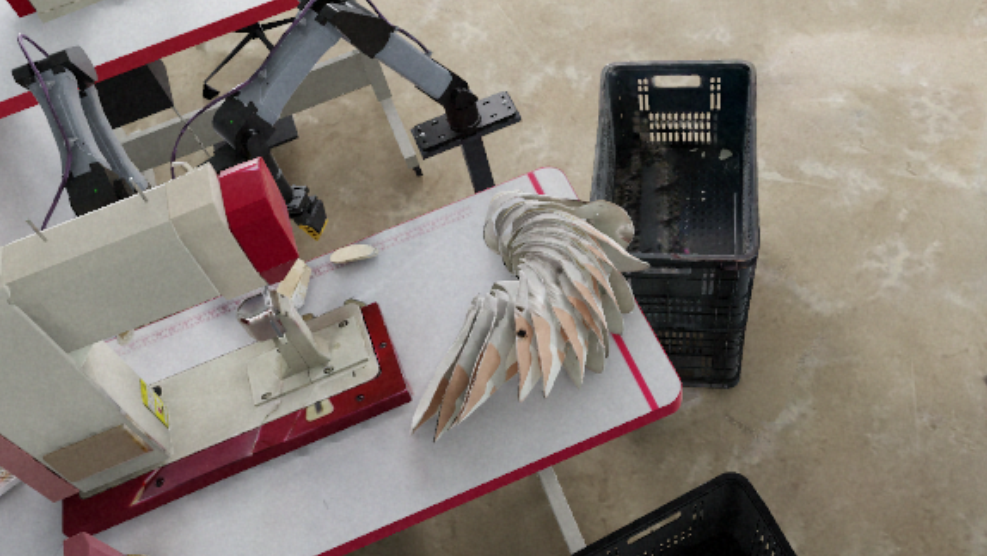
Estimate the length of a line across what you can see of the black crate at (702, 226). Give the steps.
Actual size ≈ 62.5 cm
Edge pixels: (672, 60), (677, 330)
Size in the image = sqrt((677 - 672)^2 + (330 - 60)^2) = 270 px
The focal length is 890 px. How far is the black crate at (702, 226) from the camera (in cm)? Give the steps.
Distance = focal length * actual size / size in the image = 890 * 62.5 / 270 = 206.0 cm
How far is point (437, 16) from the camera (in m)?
3.197
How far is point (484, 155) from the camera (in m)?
1.829
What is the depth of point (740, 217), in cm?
214.6
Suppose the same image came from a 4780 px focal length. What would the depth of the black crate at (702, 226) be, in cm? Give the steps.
Distance = focal length * actual size / size in the image = 4780 * 62.5 / 270 = 1106.5 cm
